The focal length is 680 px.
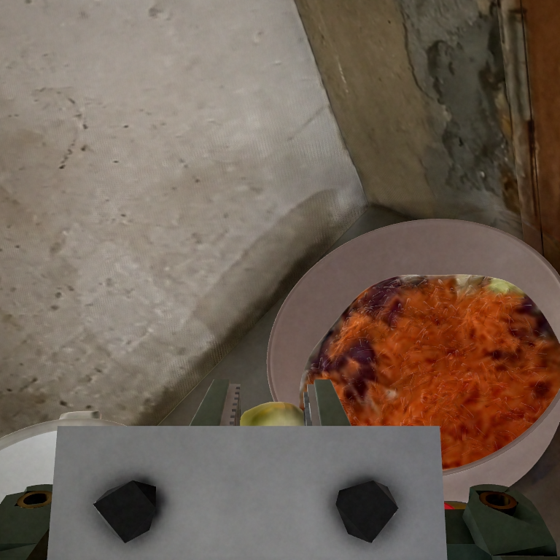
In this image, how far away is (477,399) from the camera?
21.93 inches

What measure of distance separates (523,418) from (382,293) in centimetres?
18.6

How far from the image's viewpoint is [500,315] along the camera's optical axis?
1.986 feet

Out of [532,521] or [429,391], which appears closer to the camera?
[532,521]

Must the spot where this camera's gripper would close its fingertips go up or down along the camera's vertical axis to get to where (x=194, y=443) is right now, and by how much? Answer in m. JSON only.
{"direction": "up", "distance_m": 0.028}

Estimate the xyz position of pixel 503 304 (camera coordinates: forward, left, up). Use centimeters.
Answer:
(61.0, -20.2, -2.2)

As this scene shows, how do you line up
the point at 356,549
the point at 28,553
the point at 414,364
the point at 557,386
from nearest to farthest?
1. the point at 356,549
2. the point at 28,553
3. the point at 557,386
4. the point at 414,364

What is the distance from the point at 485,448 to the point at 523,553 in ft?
1.50

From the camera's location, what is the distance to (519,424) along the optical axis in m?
0.54

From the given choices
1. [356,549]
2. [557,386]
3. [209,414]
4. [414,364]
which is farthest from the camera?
[414,364]

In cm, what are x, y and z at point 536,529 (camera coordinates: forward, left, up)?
(10.3, -3.9, -3.8)

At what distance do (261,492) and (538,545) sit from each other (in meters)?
0.07

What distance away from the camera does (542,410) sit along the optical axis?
545mm

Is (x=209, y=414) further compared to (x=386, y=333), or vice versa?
(x=386, y=333)

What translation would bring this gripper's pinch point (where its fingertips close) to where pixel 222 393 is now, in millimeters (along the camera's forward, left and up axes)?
(-11, 13, 10)

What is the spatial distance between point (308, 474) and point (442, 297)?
62.1 centimetres

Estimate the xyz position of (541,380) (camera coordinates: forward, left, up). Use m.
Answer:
(0.562, -0.217, -0.083)

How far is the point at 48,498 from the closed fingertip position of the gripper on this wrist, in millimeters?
83

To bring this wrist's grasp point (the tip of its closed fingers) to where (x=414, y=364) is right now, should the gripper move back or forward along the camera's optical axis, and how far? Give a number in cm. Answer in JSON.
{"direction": "forward", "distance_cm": 41.4}

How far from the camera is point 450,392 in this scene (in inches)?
22.08

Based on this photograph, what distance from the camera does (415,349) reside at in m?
0.61

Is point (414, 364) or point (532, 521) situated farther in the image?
point (414, 364)

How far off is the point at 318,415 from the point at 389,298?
50.6cm

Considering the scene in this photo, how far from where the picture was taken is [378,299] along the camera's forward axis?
0.67 metres

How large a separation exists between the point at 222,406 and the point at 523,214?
582 millimetres

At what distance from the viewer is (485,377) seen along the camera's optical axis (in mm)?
573

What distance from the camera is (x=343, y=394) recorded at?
0.61 meters
